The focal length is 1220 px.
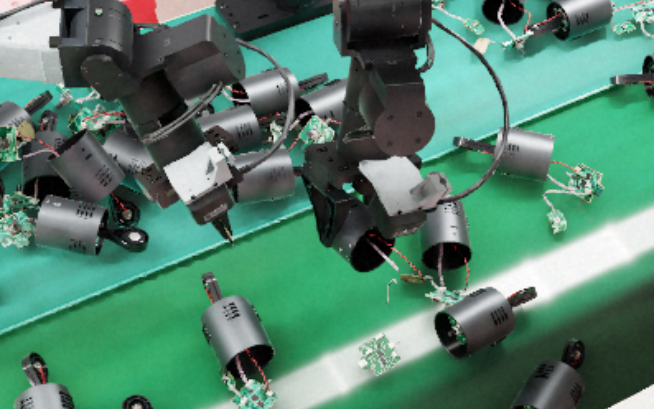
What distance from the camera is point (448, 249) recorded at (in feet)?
4.456

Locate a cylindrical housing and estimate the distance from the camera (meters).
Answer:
(236, 340), 1.211 meters

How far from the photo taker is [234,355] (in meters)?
1.205

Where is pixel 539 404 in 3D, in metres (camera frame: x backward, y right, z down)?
(-1.185, 0.207, 0.195)

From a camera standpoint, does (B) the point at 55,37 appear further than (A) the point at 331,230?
No

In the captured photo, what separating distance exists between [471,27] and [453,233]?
1.176 ft

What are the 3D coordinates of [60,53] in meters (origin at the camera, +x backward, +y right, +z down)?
(-1.104, -0.242, -0.137)

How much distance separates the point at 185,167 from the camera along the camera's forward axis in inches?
46.14

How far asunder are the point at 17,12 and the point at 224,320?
362mm

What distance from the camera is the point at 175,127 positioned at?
1.157m

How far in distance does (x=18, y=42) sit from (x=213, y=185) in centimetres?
22.0

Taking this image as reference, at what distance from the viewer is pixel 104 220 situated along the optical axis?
1.329m

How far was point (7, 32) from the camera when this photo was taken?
3.630ft

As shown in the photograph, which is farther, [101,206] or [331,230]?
[101,206]

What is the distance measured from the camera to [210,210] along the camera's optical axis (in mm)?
1150

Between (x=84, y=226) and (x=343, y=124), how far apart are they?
0.310 m

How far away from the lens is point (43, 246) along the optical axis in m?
1.300

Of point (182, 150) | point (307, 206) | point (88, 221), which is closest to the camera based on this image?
point (182, 150)
